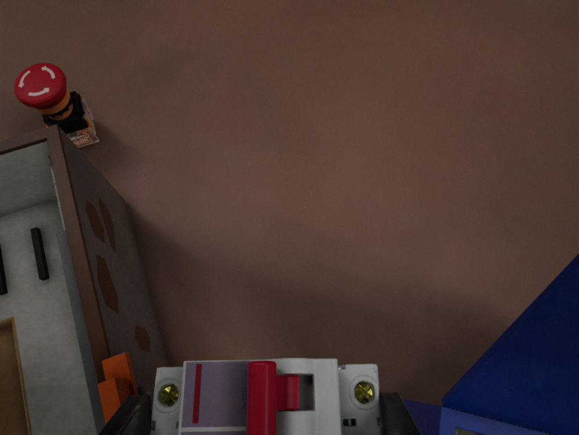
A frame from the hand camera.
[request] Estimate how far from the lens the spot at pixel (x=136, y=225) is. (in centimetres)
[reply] 37.1 centimetres
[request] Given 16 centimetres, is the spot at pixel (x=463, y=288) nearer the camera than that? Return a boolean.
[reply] False
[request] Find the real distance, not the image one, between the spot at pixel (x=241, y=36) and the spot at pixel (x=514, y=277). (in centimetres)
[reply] 35.4 centimetres
